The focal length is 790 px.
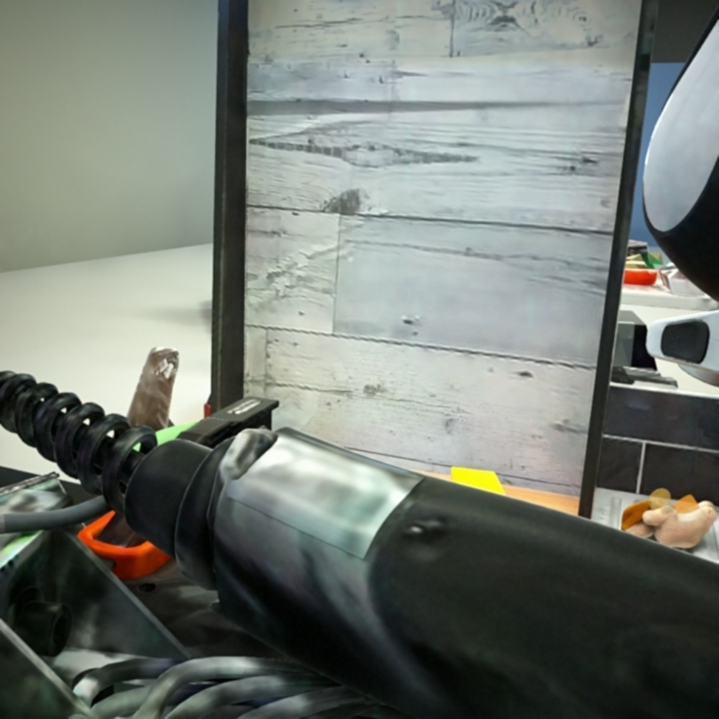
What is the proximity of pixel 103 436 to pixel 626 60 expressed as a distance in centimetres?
54.3

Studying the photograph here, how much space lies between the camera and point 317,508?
0.17 m

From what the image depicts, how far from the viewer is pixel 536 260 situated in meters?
0.66

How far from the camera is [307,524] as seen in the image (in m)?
0.17

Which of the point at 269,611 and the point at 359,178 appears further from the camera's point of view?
the point at 359,178

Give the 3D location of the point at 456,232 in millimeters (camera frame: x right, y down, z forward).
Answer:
(83, -109, 678)

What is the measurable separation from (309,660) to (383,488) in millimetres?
42

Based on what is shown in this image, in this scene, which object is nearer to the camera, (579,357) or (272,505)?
(272,505)

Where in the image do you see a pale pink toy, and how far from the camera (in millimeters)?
(665, 524), 599 millimeters

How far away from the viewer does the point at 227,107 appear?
2.242 ft

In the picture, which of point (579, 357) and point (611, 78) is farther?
point (579, 357)

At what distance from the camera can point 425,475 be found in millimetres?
179

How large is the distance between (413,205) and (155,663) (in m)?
0.55

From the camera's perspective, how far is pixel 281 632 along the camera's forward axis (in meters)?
0.17

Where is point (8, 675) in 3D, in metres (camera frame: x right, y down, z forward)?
(-0.075, 0.067, 0.168)

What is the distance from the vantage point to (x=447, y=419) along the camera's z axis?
2.349 ft

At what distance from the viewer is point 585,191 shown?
63.6 centimetres

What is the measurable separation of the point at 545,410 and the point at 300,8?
406mm
